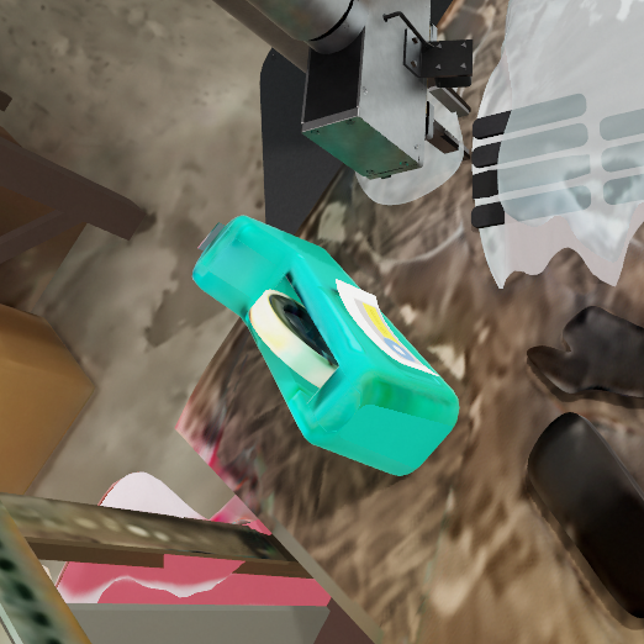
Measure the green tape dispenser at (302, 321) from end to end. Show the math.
Physical size ≈ 21.1 cm
Edges: (223, 224), (420, 465)
Apparent size = √((420 − 223)² + (465 − 224)²) = 311 px
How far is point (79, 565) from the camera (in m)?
0.54
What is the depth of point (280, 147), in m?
1.38
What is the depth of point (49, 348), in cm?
204.8
